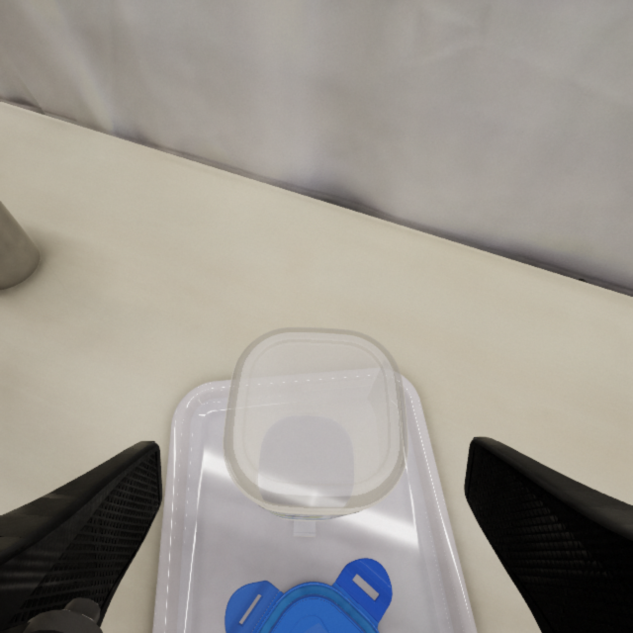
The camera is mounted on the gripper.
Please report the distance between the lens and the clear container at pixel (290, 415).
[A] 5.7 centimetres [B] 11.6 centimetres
[B] 11.6 centimetres
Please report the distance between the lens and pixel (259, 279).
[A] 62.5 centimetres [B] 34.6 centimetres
[B] 34.6 centimetres
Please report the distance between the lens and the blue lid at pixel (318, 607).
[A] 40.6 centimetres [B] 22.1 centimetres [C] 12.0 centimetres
[B] 22.1 centimetres
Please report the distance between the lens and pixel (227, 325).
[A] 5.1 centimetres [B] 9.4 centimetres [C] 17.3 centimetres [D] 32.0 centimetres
[D] 32.0 centimetres
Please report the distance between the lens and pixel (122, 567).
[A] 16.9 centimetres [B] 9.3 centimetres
[B] 9.3 centimetres
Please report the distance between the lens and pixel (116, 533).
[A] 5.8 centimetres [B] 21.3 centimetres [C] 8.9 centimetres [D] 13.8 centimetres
[C] 8.9 centimetres
